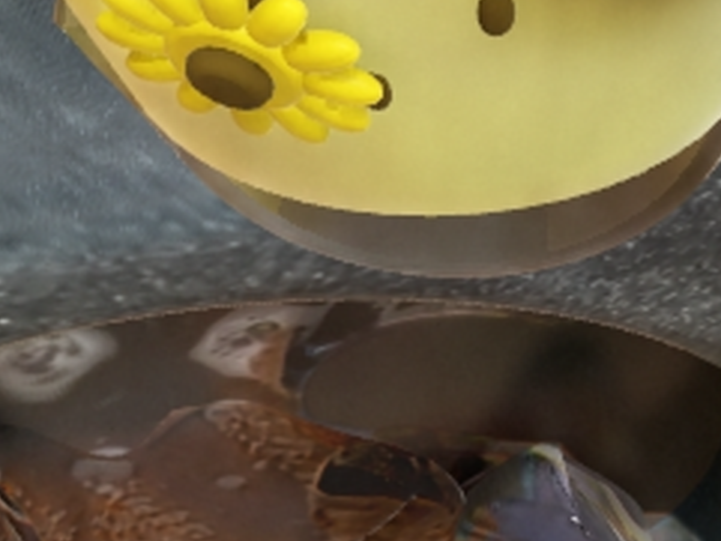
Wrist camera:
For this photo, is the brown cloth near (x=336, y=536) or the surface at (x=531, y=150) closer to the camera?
the surface at (x=531, y=150)
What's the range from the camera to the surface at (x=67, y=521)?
797 mm
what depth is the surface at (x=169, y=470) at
794 mm
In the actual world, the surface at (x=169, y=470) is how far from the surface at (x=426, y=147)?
635 mm
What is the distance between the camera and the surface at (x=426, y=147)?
172 mm
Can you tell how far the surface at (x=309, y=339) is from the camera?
728 mm
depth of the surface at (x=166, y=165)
538 mm
